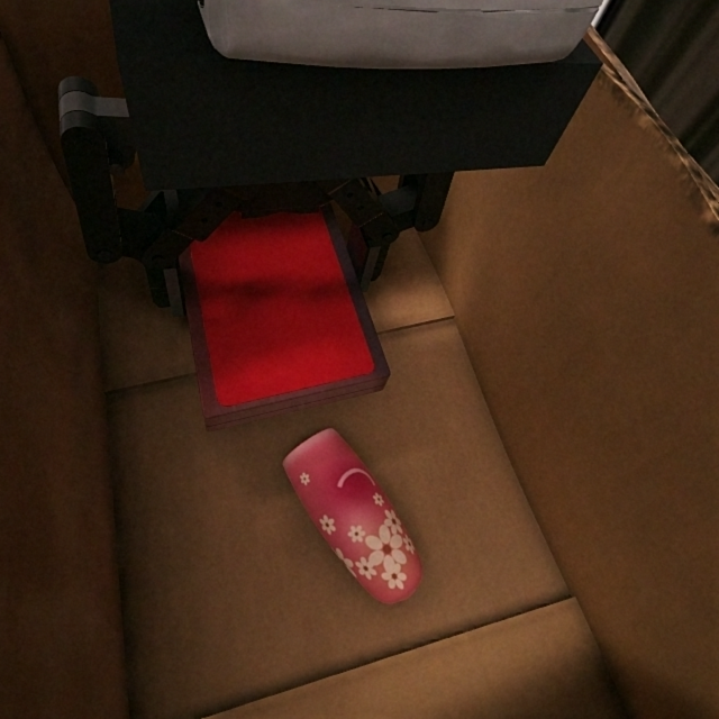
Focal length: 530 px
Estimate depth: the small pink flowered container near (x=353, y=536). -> 8.5 in.
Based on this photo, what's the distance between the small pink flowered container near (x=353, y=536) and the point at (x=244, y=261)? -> 5.3 in.
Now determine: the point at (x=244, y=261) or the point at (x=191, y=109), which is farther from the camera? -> The point at (x=244, y=261).
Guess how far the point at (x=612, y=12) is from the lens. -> 21.6 in.
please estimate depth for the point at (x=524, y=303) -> 9.3 in.
